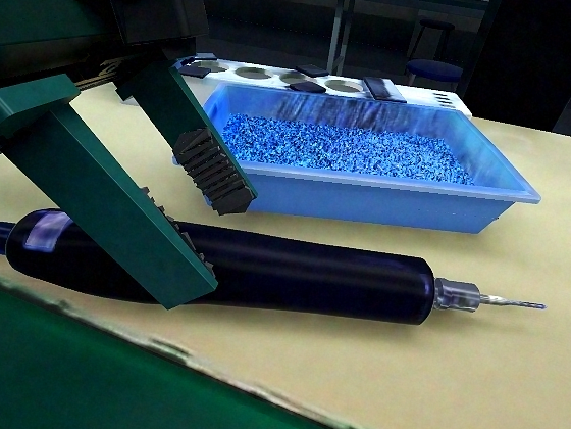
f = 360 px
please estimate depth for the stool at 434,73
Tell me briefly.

Estimated at 179.5 centimeters.

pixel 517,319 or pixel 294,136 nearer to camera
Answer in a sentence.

It looks like pixel 517,319 is nearer.

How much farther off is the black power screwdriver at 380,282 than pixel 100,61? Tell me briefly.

Roughly 4.3 centimeters.

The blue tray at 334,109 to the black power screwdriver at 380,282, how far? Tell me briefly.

Somewhere around 20.5 centimeters.

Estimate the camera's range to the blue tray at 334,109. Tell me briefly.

Estimated at 32.7 centimeters.

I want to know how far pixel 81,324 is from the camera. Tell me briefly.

Looks like 17.2 centimeters.

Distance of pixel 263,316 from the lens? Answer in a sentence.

The depth is 18.2 centimeters.

